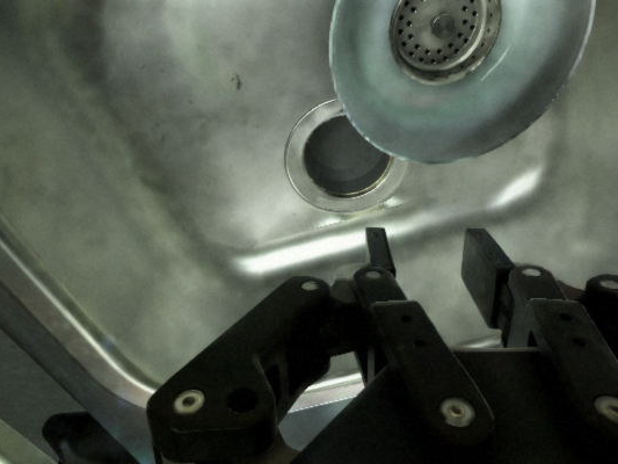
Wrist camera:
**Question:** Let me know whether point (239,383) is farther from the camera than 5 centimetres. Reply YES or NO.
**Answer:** YES

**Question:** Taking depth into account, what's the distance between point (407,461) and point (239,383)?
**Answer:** 3.4 centimetres

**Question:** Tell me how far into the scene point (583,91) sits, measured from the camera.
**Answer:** 34.6 centimetres

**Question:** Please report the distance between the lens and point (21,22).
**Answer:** 29.7 centimetres

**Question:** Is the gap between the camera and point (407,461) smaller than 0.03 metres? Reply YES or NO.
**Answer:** NO

